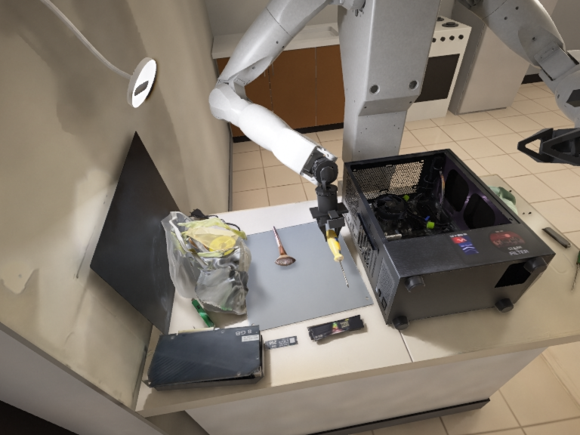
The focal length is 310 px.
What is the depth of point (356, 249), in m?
0.94
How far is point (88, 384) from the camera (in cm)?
53.9
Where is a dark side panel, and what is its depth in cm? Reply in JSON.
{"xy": [129, 265], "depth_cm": 66.7}
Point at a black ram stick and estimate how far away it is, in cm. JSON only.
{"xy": [331, 328], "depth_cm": 75.4}
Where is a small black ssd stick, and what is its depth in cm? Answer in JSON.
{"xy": [277, 341], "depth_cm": 74.9}
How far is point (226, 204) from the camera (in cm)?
235.3
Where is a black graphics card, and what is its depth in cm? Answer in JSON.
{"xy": [229, 365], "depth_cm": 66.7}
